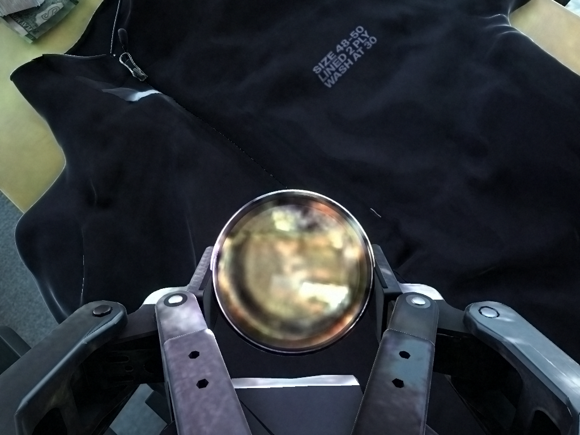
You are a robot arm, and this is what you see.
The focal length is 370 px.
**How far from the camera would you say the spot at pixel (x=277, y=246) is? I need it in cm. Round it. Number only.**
14

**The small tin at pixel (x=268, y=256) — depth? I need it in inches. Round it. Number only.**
5

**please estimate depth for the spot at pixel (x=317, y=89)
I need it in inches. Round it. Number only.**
12

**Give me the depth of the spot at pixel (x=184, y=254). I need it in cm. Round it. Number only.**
27

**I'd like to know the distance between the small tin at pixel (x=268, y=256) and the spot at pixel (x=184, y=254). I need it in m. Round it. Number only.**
0.16

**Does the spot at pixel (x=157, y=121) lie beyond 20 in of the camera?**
no

